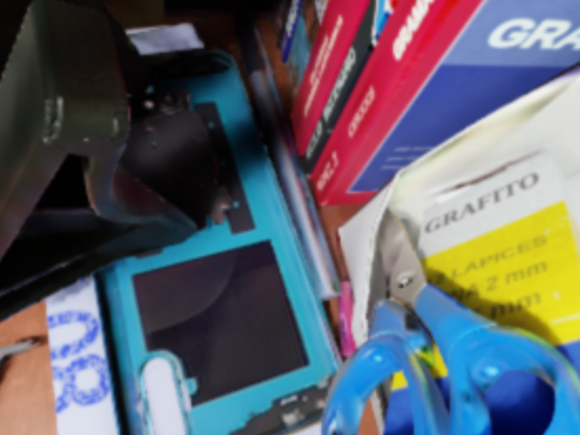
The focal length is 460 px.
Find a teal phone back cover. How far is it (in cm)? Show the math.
Location: (261, 316)
Opposite edges: (94, 291), (291, 221)
Apparent size = sqrt((291 - 94)^2 + (291 - 221)^2) = 209 px
Physical size: about 7.7 cm
Depth = focal length * physical size / apparent size = 460 * 7.7 / 209 = 16.9 cm
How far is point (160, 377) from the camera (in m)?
0.159
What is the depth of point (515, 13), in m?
0.106
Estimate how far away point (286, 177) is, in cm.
19.6
